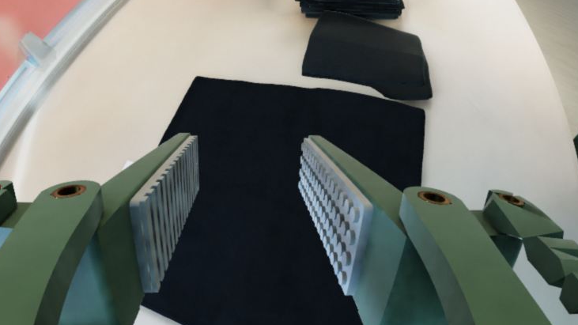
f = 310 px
Is the surface at 318,35 still farther away than 20 cm along the line the tool tip is pointing?
Yes.
My fingers need to get to the folded black towel located at 394,72. Left or right, up or down, forward or back, by how much each?
Right 19.2 cm, up 5.3 cm, forward 27.4 cm.
how far to the surface at 391,68 from gripper tips in each direction
Right 19.1 cm, up 5.8 cm, forward 28.0 cm.
how much to nudge the hand left or right for the surface at 318,35
Right 10.2 cm.
How far forward until the jaws are level with the surface at 181,108?
Approximately 31.0 cm.
Is the surface at 181,108 further left than the gripper is?
Yes.
